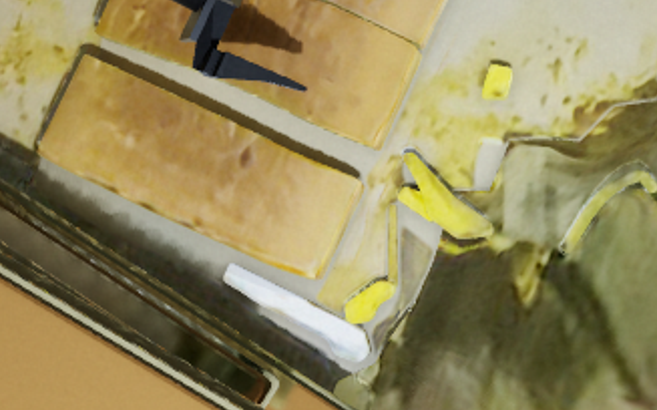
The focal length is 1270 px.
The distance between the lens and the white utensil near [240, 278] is 44.1 inches.
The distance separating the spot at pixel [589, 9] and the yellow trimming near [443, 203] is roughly 8.4 inches.
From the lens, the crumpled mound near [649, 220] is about 39.7 inches away.
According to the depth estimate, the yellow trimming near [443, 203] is 42.7 inches from the camera.
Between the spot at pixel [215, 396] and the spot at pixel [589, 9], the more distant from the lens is the spot at pixel [589, 9].
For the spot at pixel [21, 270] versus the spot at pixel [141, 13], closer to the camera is the spot at pixel [21, 270].
